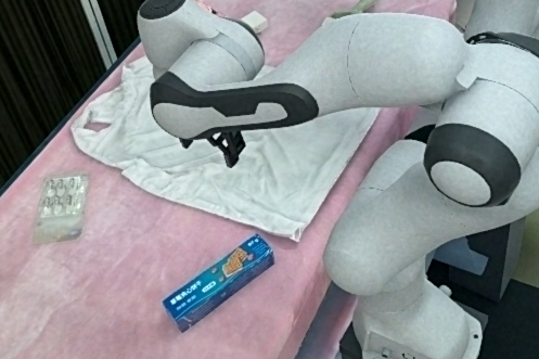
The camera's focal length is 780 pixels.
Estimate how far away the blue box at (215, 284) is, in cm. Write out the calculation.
Actual size ≈ 21.9 cm
Opposite edges: (170, 318), (269, 246)
Apparent size = √((269 - 170)² + (318 - 246)²) = 122 px
Distance from the camera = focal length · actual size / apparent size = 780 · 21.9 / 122 = 140.0 cm
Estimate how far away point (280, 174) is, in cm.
164.7
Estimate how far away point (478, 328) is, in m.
1.346
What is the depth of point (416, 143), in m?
1.170
